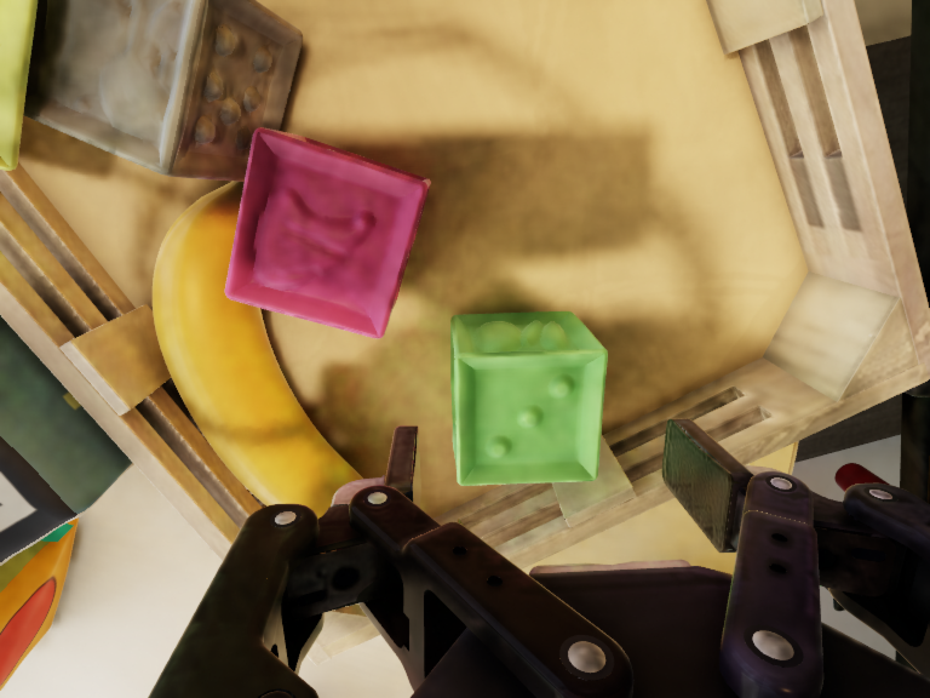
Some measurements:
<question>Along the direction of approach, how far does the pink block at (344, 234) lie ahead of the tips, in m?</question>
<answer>0.018 m</answer>
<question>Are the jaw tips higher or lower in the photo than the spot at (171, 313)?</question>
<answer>lower</answer>
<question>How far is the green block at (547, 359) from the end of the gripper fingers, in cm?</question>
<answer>3.0 cm</answer>
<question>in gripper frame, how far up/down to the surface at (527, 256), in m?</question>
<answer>up 0.051 m</answer>
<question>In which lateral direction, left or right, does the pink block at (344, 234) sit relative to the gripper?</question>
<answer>left</answer>
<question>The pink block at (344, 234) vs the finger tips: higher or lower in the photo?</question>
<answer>higher</answer>
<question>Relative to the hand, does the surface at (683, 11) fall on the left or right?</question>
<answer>right</answer>
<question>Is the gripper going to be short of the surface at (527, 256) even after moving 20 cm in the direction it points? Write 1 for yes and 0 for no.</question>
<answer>0</answer>
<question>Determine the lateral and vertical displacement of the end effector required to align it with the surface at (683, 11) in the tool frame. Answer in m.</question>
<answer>right 0.062 m, up 0.142 m</answer>
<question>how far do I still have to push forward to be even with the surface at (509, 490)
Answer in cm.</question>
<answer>6.9 cm</answer>
